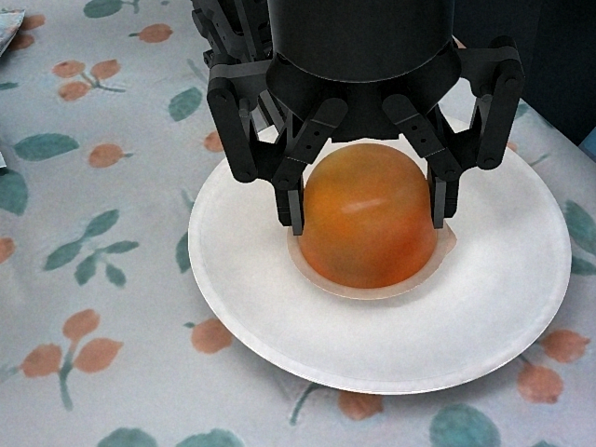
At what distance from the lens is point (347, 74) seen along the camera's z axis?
0.315 m

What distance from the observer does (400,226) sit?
397 mm

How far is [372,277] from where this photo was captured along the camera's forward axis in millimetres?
412

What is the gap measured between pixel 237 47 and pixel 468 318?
20.6cm

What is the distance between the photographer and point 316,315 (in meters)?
0.423

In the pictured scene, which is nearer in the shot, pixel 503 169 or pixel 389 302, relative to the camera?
pixel 389 302

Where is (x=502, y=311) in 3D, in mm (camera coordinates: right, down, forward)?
(105, 45, 422)

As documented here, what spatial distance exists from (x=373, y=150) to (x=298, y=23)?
0.120 metres

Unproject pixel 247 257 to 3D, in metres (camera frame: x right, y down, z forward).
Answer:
(-0.028, 0.019, 0.448)

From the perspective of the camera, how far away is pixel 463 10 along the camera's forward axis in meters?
0.774

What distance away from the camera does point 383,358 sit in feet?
1.327

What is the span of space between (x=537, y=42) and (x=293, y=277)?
374 mm

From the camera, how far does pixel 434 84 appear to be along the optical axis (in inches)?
13.85

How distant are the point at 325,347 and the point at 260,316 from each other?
0.123ft

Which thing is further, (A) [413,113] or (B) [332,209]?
(B) [332,209]

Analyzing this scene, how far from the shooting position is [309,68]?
1.053 feet

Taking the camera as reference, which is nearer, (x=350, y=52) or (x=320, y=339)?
(x=350, y=52)
